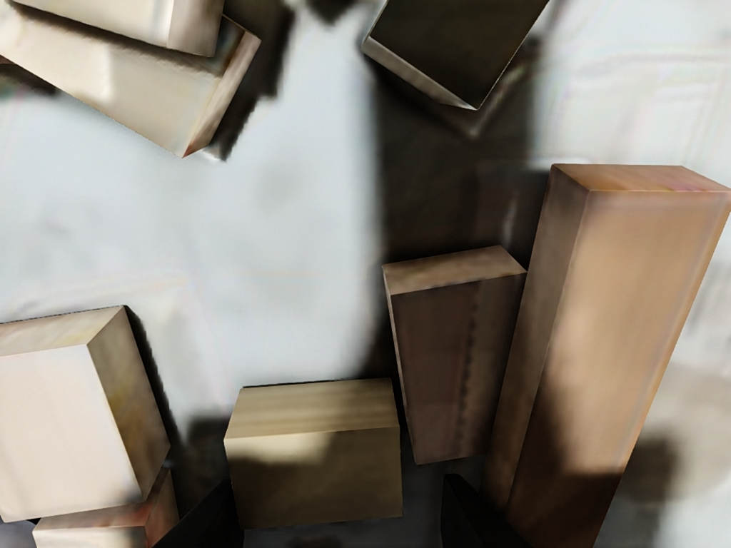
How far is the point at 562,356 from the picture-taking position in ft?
0.224

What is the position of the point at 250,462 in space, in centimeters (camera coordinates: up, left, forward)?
(-3.2, 2.0, 8.8)

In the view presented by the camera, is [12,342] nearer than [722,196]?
No

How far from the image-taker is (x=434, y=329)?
0.082m

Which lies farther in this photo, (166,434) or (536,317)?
(166,434)

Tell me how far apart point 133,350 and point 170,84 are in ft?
0.166

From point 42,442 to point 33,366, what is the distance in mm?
15

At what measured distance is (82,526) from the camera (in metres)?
0.092

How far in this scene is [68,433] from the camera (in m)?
0.085

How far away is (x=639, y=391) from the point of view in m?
0.073

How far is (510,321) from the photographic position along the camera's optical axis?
0.082 meters

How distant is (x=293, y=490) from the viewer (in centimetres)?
9.0

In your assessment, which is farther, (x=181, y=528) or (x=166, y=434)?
(x=166, y=434)

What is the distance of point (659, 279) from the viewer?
0.209 feet

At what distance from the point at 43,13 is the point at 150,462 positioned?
0.242 feet

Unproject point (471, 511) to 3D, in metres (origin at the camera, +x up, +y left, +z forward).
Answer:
(-0.039, -0.017, 0.083)

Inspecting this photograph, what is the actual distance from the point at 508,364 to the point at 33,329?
8.0 centimetres
